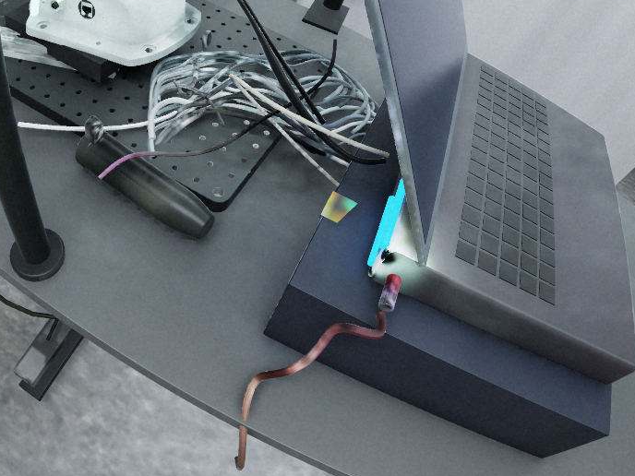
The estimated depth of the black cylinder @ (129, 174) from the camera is 0.403m.
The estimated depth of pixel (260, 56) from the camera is 0.531m.
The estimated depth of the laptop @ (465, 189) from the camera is 0.375m.
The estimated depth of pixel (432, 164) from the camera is 0.320m.
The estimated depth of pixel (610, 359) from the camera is 0.326m.
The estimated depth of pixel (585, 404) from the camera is 0.341m.
